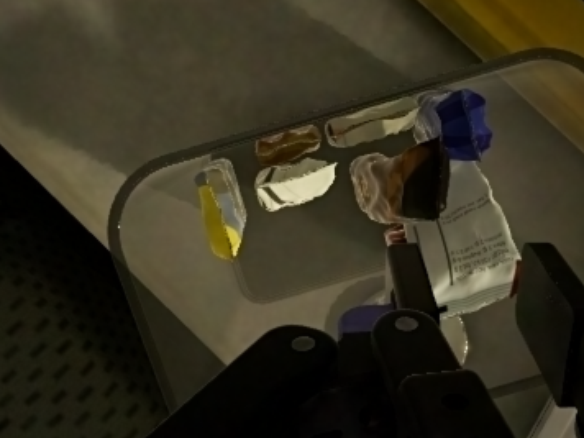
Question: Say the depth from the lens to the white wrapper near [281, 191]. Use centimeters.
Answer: 28.3 cm

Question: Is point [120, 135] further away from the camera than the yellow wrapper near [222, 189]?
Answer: yes

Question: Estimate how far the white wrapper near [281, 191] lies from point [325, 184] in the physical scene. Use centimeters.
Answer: 1.8 cm

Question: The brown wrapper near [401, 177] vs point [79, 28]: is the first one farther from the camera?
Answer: no

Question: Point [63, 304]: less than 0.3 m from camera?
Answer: no

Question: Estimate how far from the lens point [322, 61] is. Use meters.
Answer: 0.360 m

